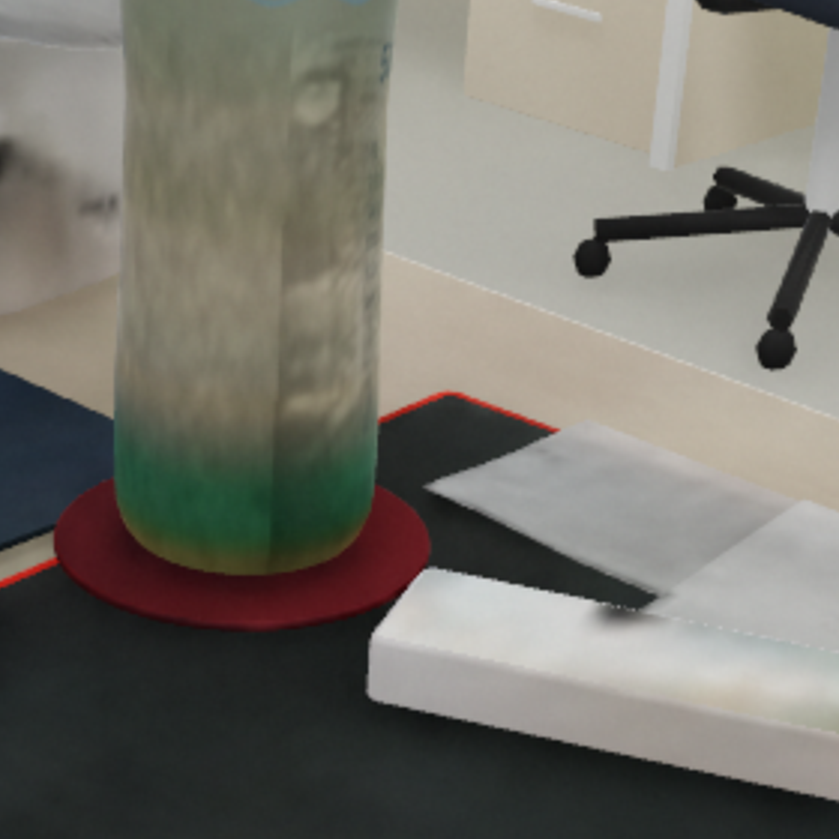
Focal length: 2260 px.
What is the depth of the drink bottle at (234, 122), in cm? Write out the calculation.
Real size ~ 5.5 cm
Edges: (122, 122), (385, 122)
Apparent size = 385 - 122 = 263 px
Distance from the camera = focal length * real size / apparent size = 2260 * 5.5 / 263 = 47.3 cm
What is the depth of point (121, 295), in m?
0.49
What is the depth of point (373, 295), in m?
0.50
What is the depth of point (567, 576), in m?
0.53
